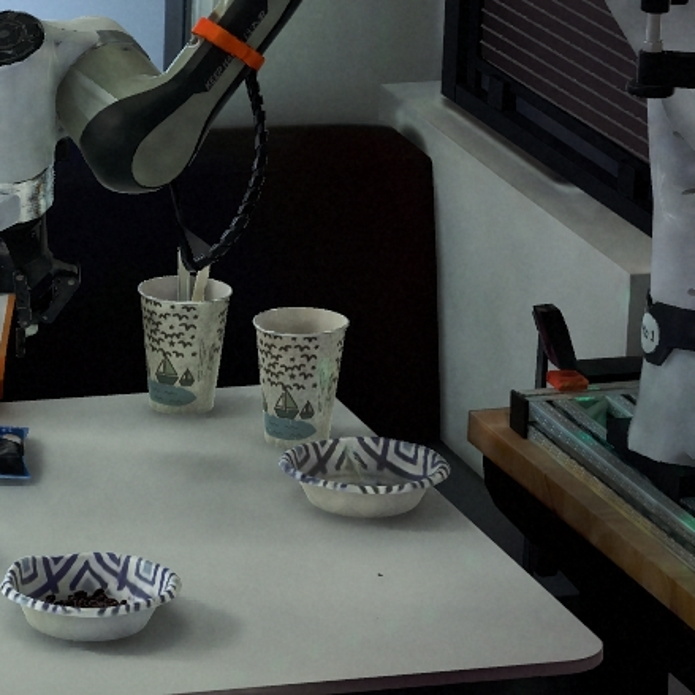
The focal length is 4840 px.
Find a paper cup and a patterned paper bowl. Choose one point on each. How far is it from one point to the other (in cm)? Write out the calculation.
Paper cup: at (296, 385), depth ≈ 440.5 cm
Patterned paper bowl: at (360, 463), depth ≈ 434.2 cm
Gap in the image plane ≈ 8.7 cm
Depth gap = 440.5 − 434.2 = 6.3 cm
Straight-line distance = √(gap in the image plane² + depth gap²) = √(8.7² + 6.3²) = 10.7 cm
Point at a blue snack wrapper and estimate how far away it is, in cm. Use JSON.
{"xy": [3, 447], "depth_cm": 437.2}
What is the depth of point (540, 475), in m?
4.457
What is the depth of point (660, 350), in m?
4.288
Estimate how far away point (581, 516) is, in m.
4.366
